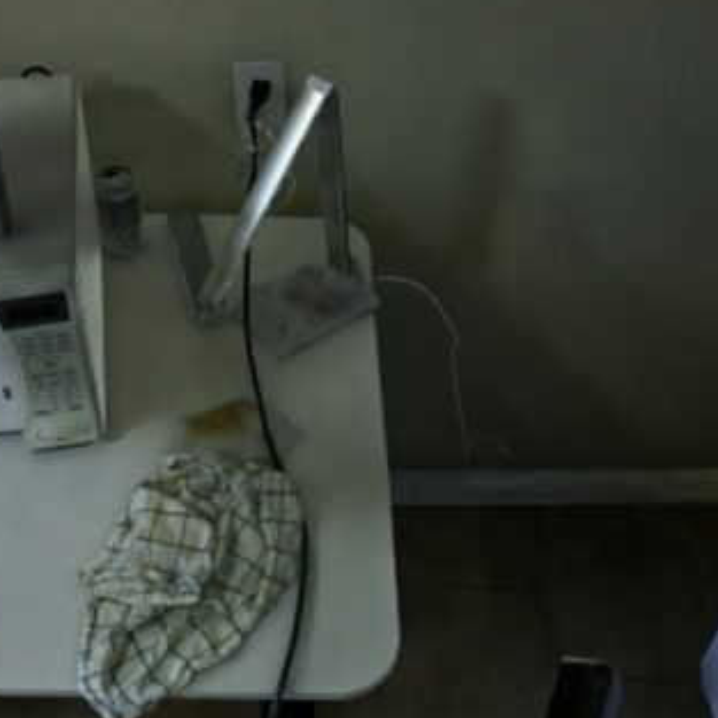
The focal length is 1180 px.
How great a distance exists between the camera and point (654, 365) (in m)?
2.205

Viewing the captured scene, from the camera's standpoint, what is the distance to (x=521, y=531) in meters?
2.355

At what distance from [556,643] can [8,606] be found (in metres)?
1.173

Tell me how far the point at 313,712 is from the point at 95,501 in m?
0.785

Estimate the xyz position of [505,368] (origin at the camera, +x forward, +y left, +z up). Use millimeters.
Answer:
(2178, -261, -17)

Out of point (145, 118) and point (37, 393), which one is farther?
point (145, 118)

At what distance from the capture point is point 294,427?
5.034 ft

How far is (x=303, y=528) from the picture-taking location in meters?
1.420

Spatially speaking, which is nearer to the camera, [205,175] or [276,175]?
[276,175]

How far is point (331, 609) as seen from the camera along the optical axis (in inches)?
53.64

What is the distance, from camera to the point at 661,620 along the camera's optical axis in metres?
2.241

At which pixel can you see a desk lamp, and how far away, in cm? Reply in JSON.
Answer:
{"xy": [324, 102], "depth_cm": 140.8}

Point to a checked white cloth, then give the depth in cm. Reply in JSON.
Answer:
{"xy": [186, 528], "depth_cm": 136.5}

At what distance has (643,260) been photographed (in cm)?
200.2

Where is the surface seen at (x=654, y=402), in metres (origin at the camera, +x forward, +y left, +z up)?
(2.284, -0.548, -0.083)

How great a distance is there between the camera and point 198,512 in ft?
4.564

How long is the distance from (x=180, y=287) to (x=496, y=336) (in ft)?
2.130

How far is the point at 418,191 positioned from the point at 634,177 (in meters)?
0.326
